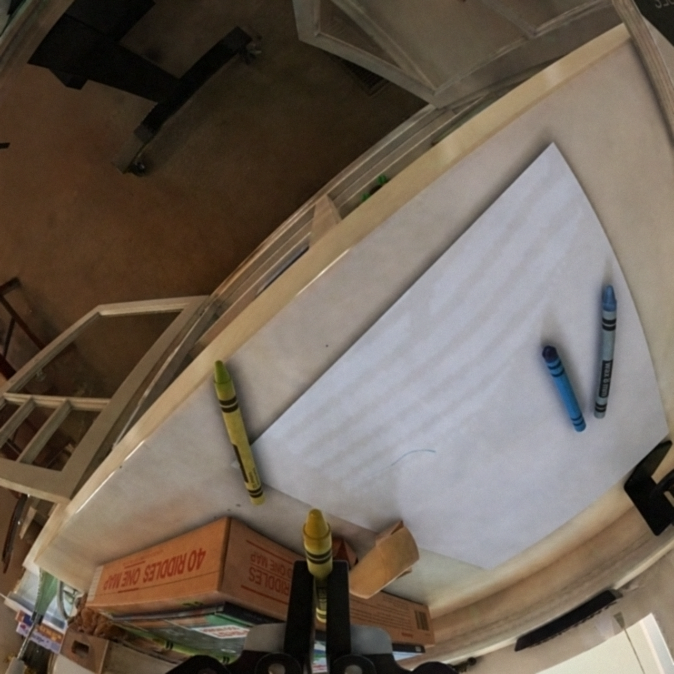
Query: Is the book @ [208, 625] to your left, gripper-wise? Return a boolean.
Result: true
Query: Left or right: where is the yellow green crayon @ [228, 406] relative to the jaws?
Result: Pretty sure it's left.
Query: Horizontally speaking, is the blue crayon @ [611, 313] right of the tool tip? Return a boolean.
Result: true
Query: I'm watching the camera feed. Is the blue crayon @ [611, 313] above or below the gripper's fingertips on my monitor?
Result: In the photo, the blue crayon @ [611, 313] is above the gripper's fingertips.
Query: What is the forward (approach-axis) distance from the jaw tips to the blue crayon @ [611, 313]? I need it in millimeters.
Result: Around 51 mm to go.
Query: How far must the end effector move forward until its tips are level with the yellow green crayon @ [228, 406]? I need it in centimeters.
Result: The yellow green crayon @ [228, 406]: 5.2 cm.
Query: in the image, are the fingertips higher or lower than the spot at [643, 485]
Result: The fingertips are lower in the image.
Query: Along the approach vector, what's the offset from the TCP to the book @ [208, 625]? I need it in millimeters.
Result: That'd be 30 mm.
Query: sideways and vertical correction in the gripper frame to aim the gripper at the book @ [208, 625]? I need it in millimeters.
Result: You'd move 82 mm to the left and 121 mm down.
